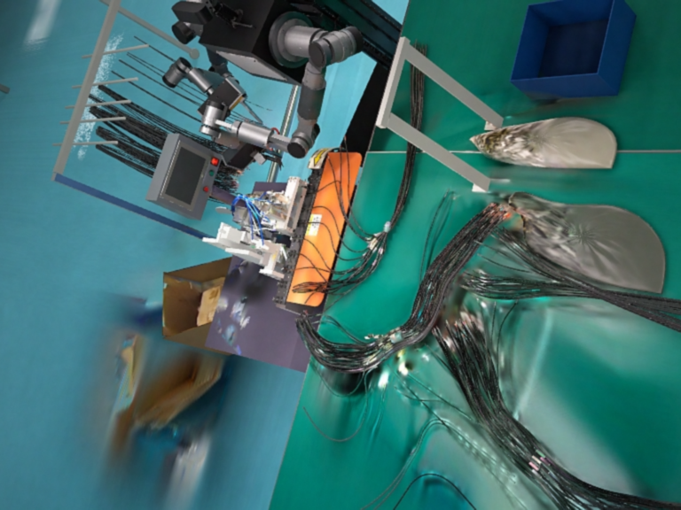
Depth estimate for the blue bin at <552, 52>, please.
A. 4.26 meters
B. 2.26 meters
B.
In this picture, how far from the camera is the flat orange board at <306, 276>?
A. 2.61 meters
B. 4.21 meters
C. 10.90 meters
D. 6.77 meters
A.
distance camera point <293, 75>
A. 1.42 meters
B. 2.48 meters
B.
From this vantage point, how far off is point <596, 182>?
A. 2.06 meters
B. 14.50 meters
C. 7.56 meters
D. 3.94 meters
A.
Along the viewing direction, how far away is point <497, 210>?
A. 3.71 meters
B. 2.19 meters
B.
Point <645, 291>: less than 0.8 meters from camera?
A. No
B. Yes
A.
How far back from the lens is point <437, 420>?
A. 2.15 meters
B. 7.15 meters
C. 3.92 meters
A.
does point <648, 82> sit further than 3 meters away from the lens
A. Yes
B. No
B.
